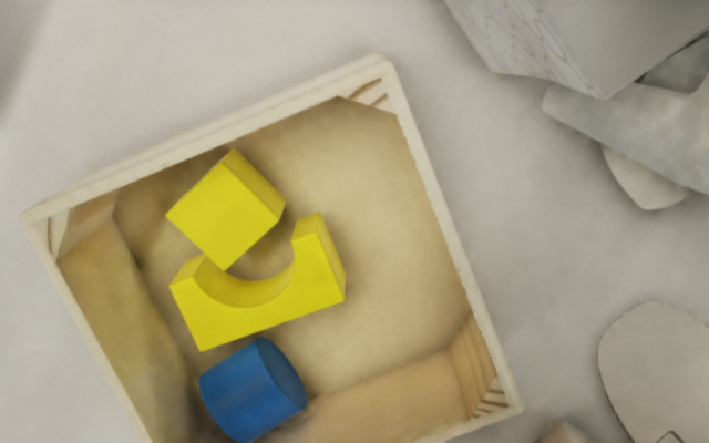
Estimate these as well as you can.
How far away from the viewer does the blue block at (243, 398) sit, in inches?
11.2 inches
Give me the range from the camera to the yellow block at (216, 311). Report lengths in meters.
0.272 meters
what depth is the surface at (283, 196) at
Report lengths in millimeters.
291 millimeters
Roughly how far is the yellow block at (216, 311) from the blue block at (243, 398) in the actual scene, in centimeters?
3.9 centimeters
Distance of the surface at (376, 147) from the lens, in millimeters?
285 millimeters
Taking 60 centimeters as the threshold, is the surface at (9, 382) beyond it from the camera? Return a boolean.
false
